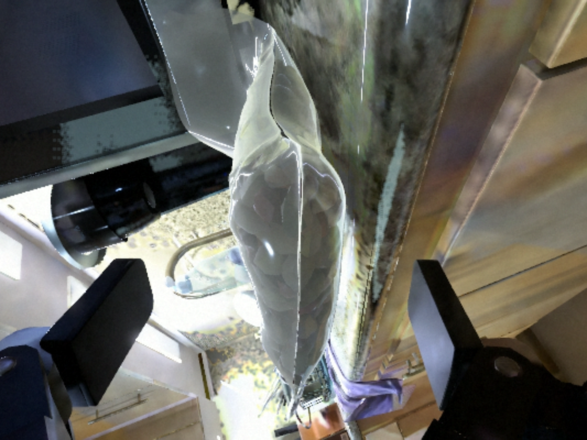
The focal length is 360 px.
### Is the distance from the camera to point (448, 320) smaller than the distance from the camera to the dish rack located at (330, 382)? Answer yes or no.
yes

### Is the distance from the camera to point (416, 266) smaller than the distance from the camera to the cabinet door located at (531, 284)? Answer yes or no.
yes

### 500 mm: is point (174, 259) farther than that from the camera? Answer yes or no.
yes

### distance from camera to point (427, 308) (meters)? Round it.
0.10 m

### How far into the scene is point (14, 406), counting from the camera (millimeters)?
67 mm

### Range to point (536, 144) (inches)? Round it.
10 in

